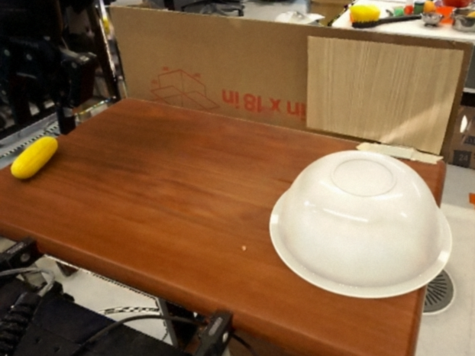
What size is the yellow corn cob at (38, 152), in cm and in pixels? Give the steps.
True size ~ 8.3 cm
Opposite edges: (15, 176), (54, 137)
Size in the image = sqrt((54 - 15)**2 + (176 - 137)**2) = 55 px
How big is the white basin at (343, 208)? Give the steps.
True size ~ 17.4 cm
Opposite edges: (298, 175), (428, 282)
Size in the image = sqrt((428 - 298)**2 + (282 - 175)**2) = 168 px
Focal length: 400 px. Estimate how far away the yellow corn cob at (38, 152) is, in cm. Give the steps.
Distance = focal length * true size / size in the image = 400 * 8.3 / 55 = 60.4 cm
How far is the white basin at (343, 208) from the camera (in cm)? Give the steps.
Distance = focal length * true size / size in the image = 400 * 17.4 / 168 = 41.4 cm
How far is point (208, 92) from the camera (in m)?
0.71
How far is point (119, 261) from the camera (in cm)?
42.9
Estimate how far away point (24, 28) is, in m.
0.40
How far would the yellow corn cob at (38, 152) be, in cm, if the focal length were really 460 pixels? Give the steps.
Distance = focal length * true size / size in the image = 460 * 8.3 / 55 = 69.4 cm
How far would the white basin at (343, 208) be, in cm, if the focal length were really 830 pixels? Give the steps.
Distance = focal length * true size / size in the image = 830 * 17.4 / 168 = 86.0 cm
